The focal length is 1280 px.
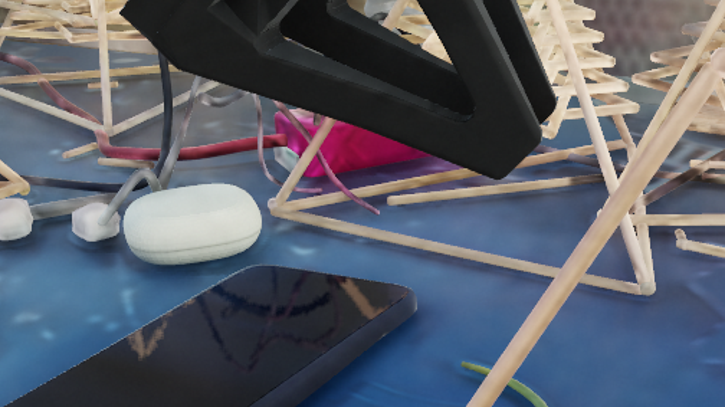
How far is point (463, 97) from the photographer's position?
31.7cm

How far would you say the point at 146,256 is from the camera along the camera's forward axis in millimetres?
560

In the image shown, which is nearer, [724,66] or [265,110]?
[724,66]

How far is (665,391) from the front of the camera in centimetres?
43.0

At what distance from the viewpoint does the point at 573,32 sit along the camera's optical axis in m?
0.572

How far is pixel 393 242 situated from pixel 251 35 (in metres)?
0.313

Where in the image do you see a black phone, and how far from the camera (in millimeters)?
[245, 332], 476 millimeters

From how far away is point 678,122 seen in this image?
279 mm

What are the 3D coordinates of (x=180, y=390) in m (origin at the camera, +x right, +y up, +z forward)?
(-0.062, -0.063, 0.434)

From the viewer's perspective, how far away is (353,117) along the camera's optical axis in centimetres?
27.8

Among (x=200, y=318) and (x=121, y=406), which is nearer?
(x=121, y=406)

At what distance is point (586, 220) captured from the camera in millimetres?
591

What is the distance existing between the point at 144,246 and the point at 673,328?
22.8 cm

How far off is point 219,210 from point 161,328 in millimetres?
93

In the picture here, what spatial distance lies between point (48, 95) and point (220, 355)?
47.9cm

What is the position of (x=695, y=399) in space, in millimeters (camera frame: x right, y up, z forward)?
(112, -66, 424)

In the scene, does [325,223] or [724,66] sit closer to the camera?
[724,66]

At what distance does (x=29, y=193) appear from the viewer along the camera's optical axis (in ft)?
2.256
